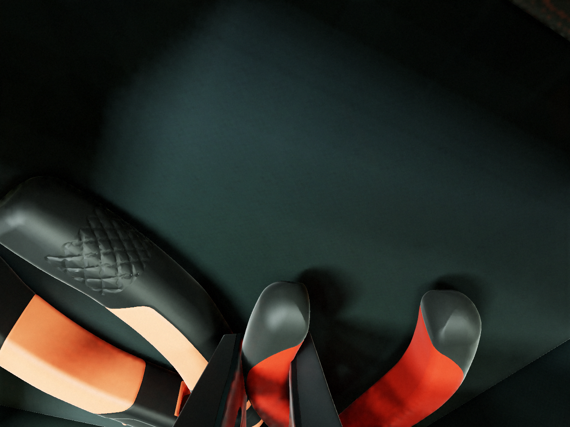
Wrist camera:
| depth order the point at (491, 340) vs the point at (254, 66) - farther | the point at (491, 340) |
| the small red pliers @ (431, 347) z-depth | 8.1 centimetres |
| estimated depth of the point at (21, 94) | 7.1 centimetres |
| measured depth of the point at (490, 385) | 13.0 centimetres |
| distance from the small red pliers @ (431, 347) to the point at (21, 94) | 9.2 centimetres |
| depth reading for the point at (146, 208) | 8.6 centimetres |
| estimated depth of the point at (532, 9) | 5.3 centimetres |
